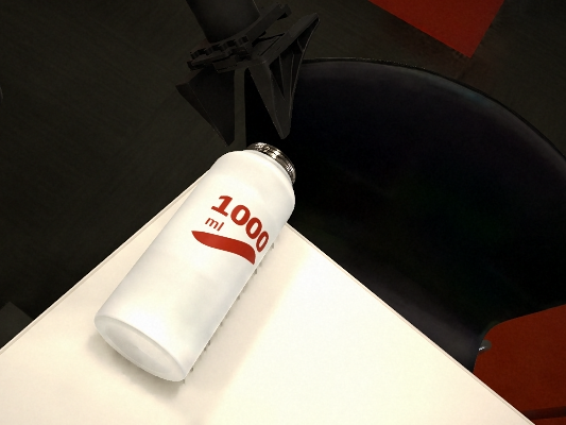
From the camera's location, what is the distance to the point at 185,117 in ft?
5.293

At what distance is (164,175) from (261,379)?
99.6 centimetres

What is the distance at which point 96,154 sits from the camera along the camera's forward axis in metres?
1.502

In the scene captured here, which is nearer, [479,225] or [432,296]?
[479,225]

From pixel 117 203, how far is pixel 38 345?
36.30 inches

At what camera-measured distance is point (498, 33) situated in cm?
204.8

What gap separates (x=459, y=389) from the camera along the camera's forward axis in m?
0.622

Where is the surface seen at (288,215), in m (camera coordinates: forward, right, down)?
(0.612, 0.005, 0.003)

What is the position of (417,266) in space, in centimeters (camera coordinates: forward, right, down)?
(94.5, 19.7, 7.8)

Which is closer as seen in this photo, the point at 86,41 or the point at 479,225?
the point at 479,225

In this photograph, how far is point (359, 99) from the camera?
0.749 metres

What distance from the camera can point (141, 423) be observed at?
0.540 metres

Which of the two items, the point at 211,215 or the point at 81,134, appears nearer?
the point at 211,215

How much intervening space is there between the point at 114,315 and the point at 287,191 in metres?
0.197

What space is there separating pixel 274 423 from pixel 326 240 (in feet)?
1.415

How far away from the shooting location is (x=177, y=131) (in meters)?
1.587

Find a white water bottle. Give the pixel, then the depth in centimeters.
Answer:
(221, 236), 54.6 centimeters

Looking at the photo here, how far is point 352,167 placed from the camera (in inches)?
33.23
